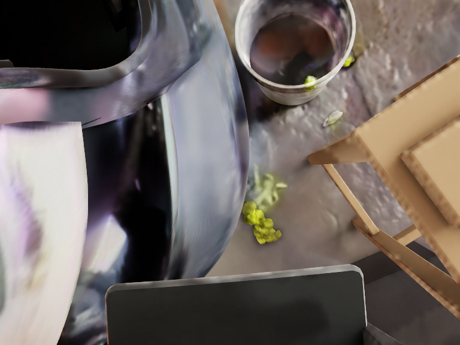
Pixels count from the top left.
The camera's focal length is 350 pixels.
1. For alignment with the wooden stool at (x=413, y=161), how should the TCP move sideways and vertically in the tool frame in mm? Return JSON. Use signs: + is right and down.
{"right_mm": 159, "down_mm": 0}
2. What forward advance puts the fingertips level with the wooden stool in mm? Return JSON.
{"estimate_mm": 192}
